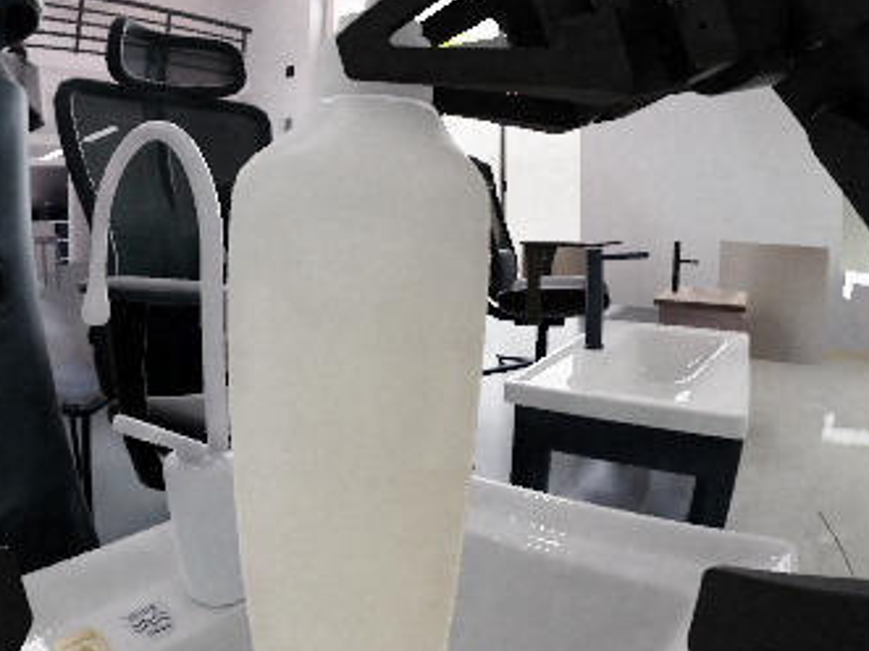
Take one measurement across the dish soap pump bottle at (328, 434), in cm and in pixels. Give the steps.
True span ~ 6.3 cm
Edges: (231, 434), (474, 434)
Span in pixels = 474 - 231 = 243 px
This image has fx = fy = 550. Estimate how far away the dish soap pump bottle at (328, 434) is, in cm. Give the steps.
Distance from the camera = focal length * true span / span in pixels = 550 * 6.3 / 243 = 14.3 cm
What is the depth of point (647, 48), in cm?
13.3
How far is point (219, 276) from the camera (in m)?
0.351
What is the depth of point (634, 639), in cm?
36.6
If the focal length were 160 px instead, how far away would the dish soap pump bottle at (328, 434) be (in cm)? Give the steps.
Distance from the camera = focal length * true span / span in pixels = 160 * 6.3 / 243 = 4.1 cm
